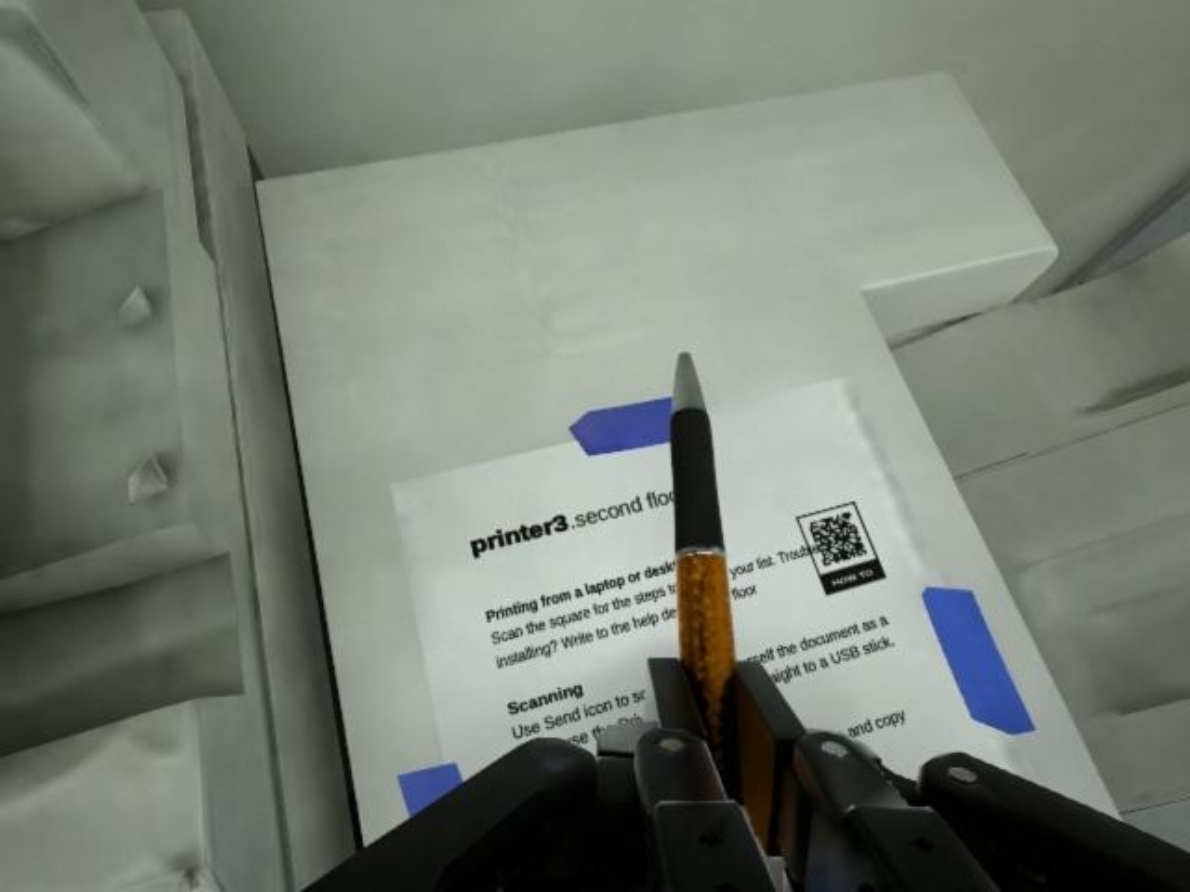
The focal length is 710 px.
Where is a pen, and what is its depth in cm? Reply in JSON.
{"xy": [696, 571], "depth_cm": 16.1}
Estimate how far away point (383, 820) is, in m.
0.254
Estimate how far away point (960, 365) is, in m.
0.417
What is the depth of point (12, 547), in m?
0.226
